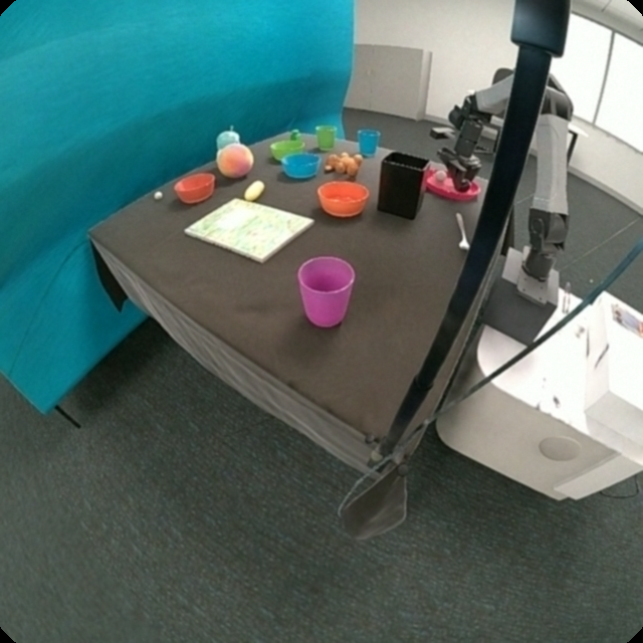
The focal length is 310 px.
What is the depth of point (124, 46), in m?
0.446
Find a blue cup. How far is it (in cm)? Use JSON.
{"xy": [366, 142], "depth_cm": 93.0}
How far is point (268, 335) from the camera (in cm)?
44.9
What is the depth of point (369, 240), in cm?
61.0
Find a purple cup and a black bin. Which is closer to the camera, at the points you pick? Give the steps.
Purple cup: pixel (318, 295), depth: about 39.2 cm
Black bin: pixel (400, 199), depth: about 64.3 cm
Compare the depths: 39.2 < 64.3
Closer to the camera: purple cup
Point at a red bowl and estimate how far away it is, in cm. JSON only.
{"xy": [200, 182], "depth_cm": 78.9}
